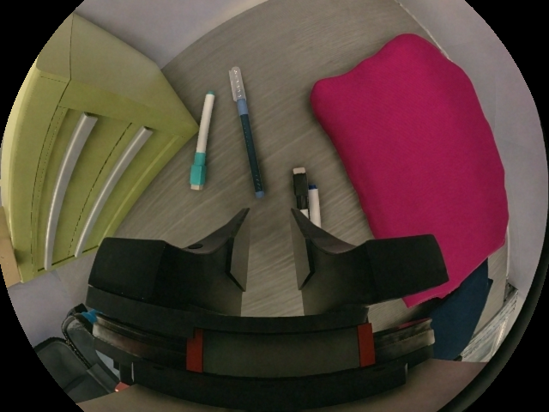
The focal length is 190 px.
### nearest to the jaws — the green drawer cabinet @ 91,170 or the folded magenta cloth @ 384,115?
the folded magenta cloth

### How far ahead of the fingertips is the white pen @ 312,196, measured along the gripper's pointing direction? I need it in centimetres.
2.9 cm

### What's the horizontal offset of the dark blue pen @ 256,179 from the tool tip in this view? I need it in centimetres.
left: 1.2 cm

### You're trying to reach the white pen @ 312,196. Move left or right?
right

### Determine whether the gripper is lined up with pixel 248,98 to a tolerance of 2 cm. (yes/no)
no

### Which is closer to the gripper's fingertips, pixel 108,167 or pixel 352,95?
pixel 352,95

